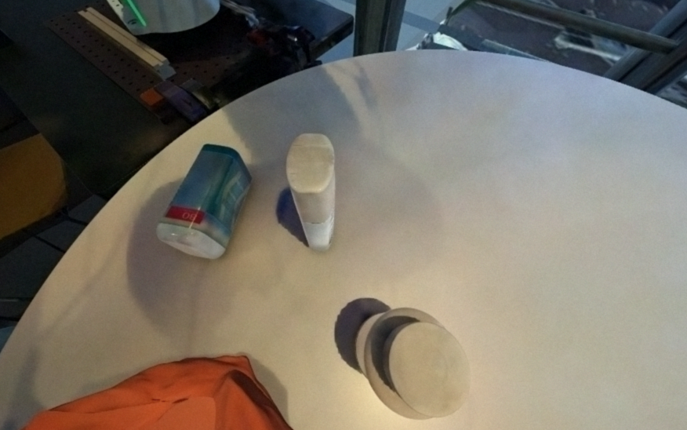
The yellow seat at (x=22, y=199) is at a depth of 635 mm.
The white deodorant stick at (x=315, y=239) has a depth from the camera of 205 mm.
The distance from the camera to the surface at (x=493, y=118) is 329 mm.
